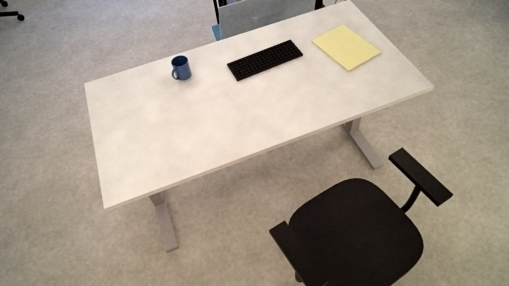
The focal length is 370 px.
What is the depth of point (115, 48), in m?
3.132
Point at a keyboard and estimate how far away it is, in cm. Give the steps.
Location: (277, 57)
Edges: (231, 72), (297, 47)
Span in pixels = √((297 - 231)² + (72 - 47)²) = 71 px
Physical span ≈ 35.7 cm
Distance from the camera = focal length × physical span / span in pixels = 370 × 35.7 / 71 = 186.0 cm
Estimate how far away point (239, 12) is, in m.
2.076
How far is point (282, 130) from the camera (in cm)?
158.2
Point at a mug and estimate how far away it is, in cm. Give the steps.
Location: (181, 74)
Edges: (180, 55), (181, 80)
Span in pixels = √((181 - 180)² + (80 - 55)²) = 25 px
Physical span ≈ 12.0 cm
Distance from the camera = focal length × physical span / span in pixels = 370 × 12.0 / 25 = 177.6 cm
